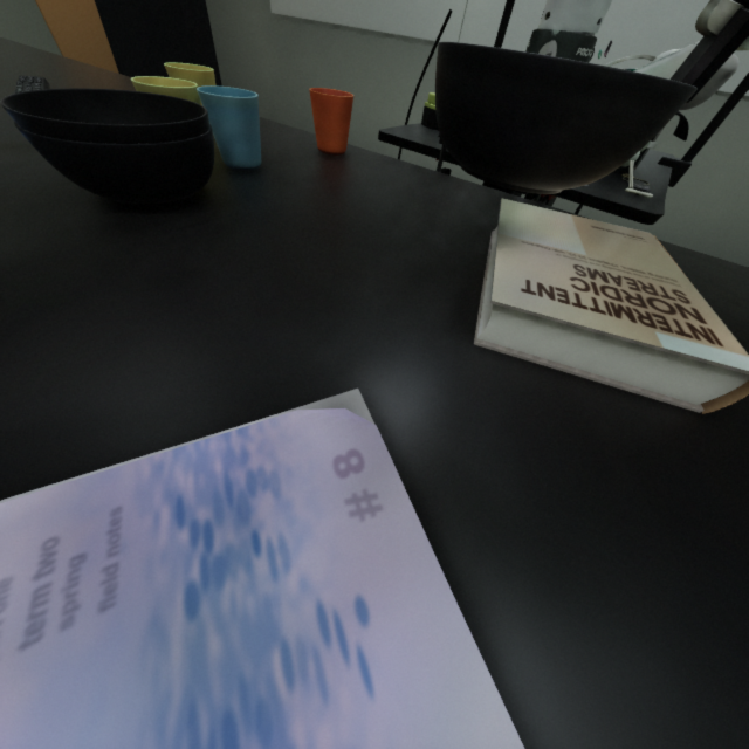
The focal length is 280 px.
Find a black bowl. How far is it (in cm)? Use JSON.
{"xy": [522, 145], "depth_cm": 17.5}
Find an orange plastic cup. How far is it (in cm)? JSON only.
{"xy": [336, 116], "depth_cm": 48.6}
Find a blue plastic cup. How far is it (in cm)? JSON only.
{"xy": [244, 143], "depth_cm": 40.1}
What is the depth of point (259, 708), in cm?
8.6
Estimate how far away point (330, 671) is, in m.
0.093
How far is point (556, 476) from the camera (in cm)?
16.7
